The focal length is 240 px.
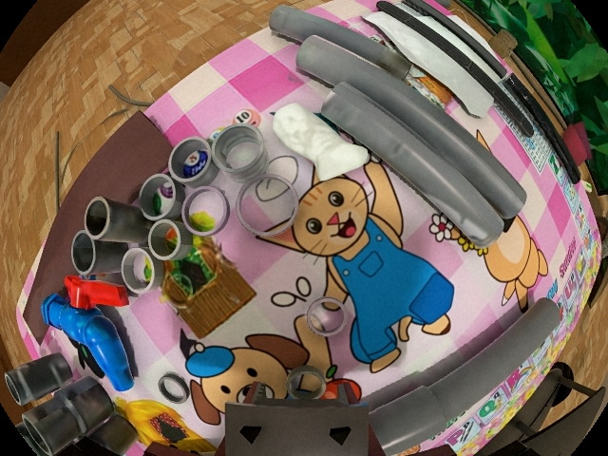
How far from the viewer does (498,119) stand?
0.151 metres

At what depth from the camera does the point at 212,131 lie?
0.148 meters

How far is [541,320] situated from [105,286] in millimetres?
305

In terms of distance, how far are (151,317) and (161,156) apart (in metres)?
0.113

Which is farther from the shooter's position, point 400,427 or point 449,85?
point 449,85

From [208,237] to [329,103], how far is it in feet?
0.356

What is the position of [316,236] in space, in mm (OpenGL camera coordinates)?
(8, -5, -142)

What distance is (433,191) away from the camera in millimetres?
125

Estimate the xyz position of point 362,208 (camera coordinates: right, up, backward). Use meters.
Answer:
(0.035, 0.012, -0.143)

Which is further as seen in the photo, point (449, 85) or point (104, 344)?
point (449, 85)

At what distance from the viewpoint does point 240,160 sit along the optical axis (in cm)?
14.6

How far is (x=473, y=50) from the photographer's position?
0.154 m

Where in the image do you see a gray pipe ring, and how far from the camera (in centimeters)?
[306,368], 12.9 centimeters

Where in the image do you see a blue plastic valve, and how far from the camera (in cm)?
(85, 293), 11.7 cm

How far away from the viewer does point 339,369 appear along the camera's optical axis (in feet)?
0.440

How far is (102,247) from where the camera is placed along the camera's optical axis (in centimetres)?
11.2

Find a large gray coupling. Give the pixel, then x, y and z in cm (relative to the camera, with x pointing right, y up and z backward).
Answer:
[99,401], at (-17.5, -14.8, -11.4)

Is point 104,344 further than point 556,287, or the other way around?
point 556,287

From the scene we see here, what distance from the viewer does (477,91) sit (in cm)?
15.0

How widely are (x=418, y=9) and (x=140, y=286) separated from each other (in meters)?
0.366
